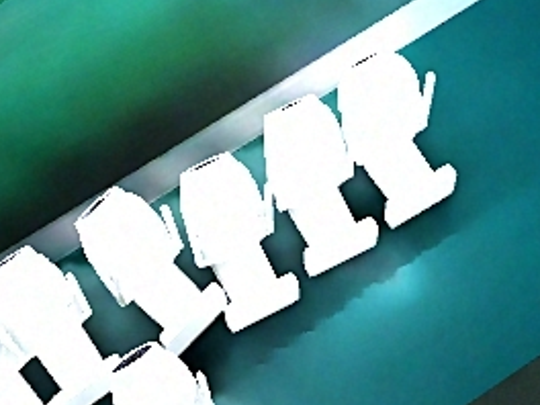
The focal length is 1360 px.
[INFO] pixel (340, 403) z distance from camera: 5.0 feet
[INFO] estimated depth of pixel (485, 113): 5.2 feet
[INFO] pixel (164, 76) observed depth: 5.2 feet
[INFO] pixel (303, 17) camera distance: 5.3 feet
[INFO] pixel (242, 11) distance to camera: 5.3 feet
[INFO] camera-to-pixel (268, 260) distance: 5.1 feet
